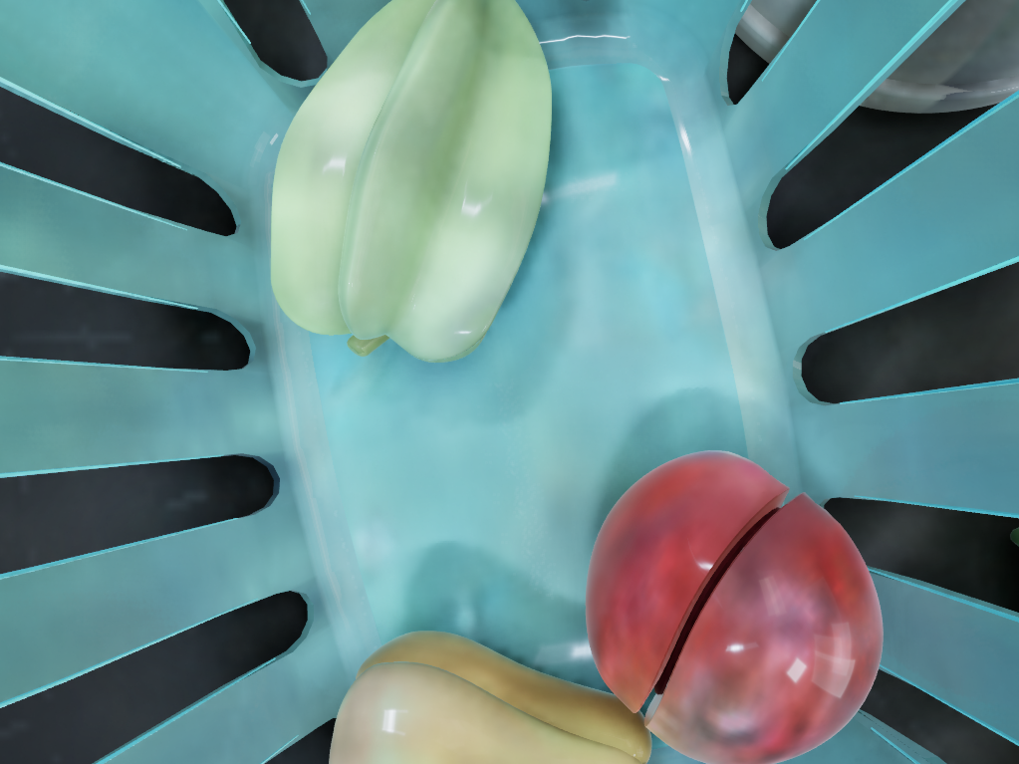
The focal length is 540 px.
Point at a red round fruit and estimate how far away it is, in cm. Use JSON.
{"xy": [759, 602], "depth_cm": 7.5}
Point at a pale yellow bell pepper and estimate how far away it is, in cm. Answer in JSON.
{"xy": [439, 739], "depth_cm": 9.2}
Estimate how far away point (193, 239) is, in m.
0.117
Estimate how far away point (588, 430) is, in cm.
12.8
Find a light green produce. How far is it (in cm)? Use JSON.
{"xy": [381, 210], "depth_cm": 8.6}
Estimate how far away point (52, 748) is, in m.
0.151
